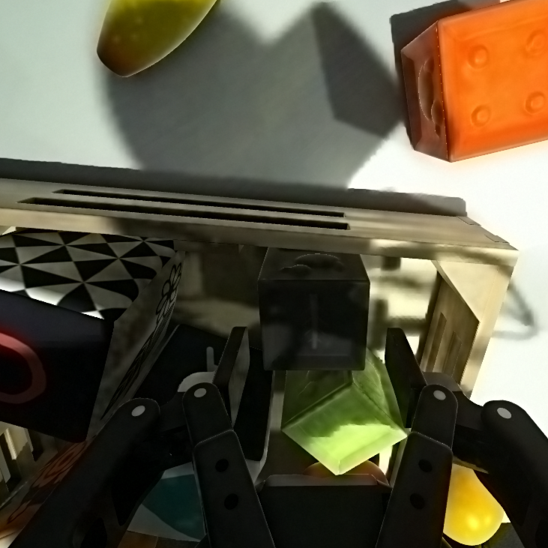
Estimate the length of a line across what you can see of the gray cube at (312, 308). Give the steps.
Physical size ~ 5.4 cm
Endpoints: (259, 308), (368, 308)
Apparent size = 368 - 259 = 109 px
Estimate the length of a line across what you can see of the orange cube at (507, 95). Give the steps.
Physical size ~ 5.5 cm
Endpoints: (486, 6), (519, 146)
Apparent size = sqrt((519 - 486)**2 + (146 - 6)**2) = 144 px
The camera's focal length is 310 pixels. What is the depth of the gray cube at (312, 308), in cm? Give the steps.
Depth = focal length * physical size / apparent size = 310 * 5.4 / 109 = 15.4 cm
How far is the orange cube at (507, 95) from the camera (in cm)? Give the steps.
Depth = focal length * physical size / apparent size = 310 * 5.5 / 144 = 11.8 cm
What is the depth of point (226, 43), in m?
0.165
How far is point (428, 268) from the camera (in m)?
0.204
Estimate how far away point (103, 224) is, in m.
0.142
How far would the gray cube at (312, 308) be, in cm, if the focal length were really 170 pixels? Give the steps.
Depth = focal length * physical size / apparent size = 170 * 5.4 / 109 = 8.4 cm
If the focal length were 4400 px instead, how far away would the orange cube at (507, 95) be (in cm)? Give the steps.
Depth = focal length * physical size / apparent size = 4400 * 5.5 / 144 = 168.1 cm
